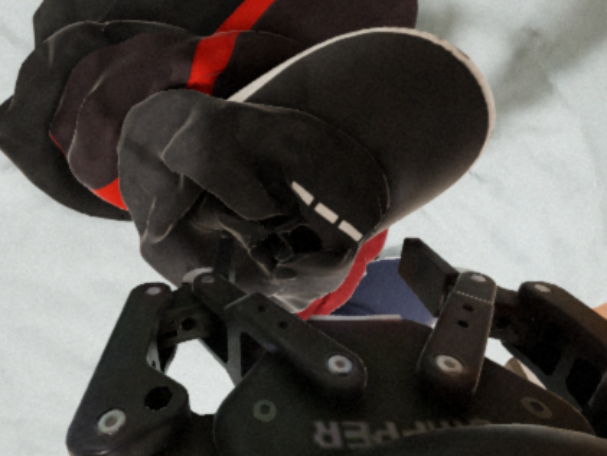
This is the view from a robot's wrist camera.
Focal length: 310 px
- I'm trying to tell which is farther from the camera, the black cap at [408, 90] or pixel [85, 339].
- Looks like pixel [85, 339].
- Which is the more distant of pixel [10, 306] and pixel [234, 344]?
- pixel [10, 306]
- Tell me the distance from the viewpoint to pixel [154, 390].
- Looks like 6.6 centimeters.
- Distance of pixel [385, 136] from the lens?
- Estimated at 15.5 centimeters.
